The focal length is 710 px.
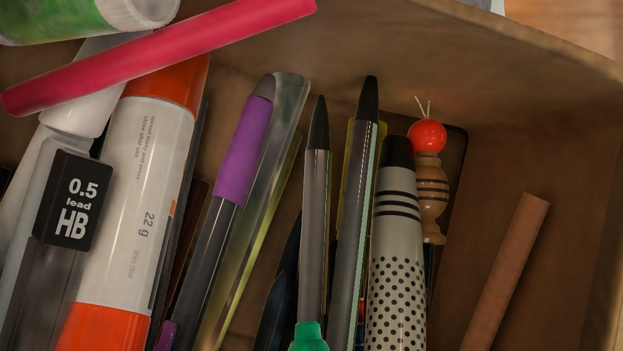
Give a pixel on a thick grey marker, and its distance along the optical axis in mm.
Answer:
(389, 272), 215 mm

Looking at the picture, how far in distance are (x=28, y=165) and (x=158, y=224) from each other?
41mm

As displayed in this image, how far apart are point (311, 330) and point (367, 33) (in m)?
0.088

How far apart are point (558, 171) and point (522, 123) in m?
0.027

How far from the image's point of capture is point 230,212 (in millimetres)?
213

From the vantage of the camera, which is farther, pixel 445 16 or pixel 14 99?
pixel 14 99

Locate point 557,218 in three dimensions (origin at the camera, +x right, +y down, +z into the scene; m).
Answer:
(0.069, 0.012, 0.199)

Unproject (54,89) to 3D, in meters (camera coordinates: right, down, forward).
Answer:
(-0.068, -0.023, 0.188)

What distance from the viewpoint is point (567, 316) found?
18.3cm

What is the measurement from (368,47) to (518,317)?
0.290ft

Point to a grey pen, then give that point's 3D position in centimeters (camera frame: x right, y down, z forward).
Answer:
(312, 266), at (0.0, 2.8, 21.9)

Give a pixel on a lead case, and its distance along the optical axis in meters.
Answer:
(53, 290), 0.191 meters

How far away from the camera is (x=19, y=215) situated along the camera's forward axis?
19.7 cm

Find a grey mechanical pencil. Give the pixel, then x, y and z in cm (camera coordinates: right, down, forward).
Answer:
[361, 166], at (1.5, -0.3, 21.8)

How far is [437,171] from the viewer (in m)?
0.232

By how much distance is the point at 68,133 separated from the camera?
0.209 metres

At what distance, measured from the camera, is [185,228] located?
0.235 metres

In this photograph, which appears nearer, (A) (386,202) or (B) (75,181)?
(B) (75,181)

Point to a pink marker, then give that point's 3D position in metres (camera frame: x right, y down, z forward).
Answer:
[203, 35], at (-0.026, -0.033, 0.170)

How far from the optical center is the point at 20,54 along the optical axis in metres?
0.235

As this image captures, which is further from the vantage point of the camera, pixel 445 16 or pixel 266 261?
pixel 266 261

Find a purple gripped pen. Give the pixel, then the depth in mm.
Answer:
(248, 124), 219 mm

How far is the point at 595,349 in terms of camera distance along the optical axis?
6.66 inches
